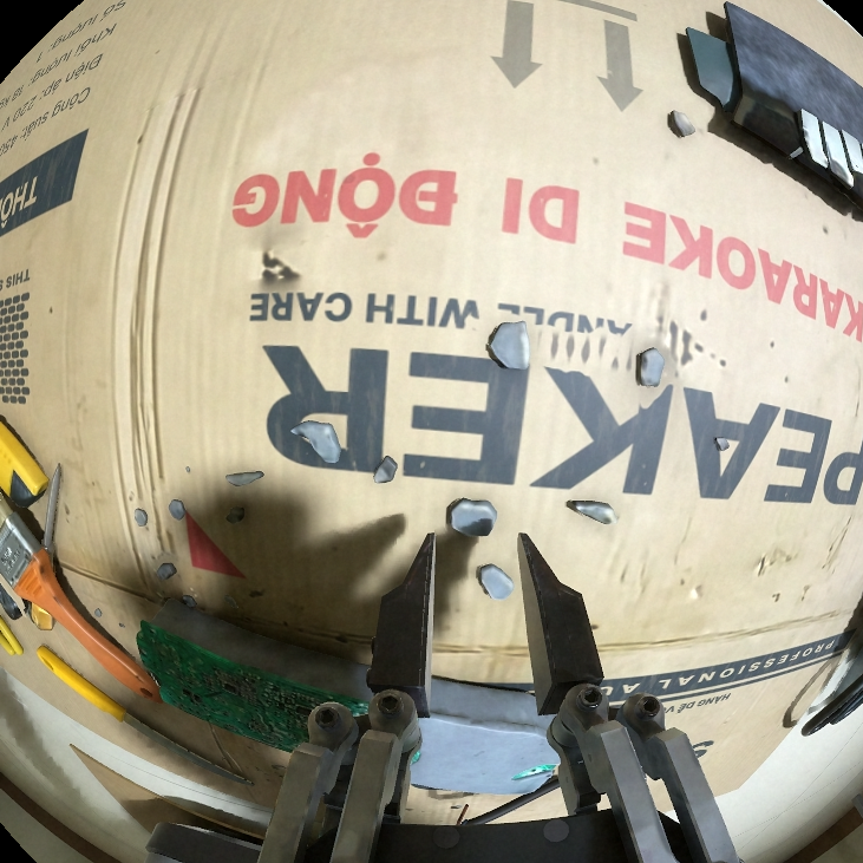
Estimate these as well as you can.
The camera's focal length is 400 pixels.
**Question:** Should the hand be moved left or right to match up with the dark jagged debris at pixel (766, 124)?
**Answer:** right

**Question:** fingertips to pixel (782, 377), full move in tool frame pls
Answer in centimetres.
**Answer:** right: 14.5 centimetres, up: 5.0 centimetres, forward: 4.0 centimetres

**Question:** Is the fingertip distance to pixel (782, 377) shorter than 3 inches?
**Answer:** no

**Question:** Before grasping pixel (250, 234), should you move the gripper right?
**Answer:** no

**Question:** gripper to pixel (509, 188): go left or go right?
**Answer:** right

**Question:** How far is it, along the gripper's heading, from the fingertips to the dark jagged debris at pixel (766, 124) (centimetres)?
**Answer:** 5.7 centimetres

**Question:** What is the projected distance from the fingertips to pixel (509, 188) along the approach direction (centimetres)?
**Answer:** 5.7 centimetres

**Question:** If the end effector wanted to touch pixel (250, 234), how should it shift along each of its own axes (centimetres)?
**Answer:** left: 8.7 centimetres, up: 10.1 centimetres, forward: 5.3 centimetres

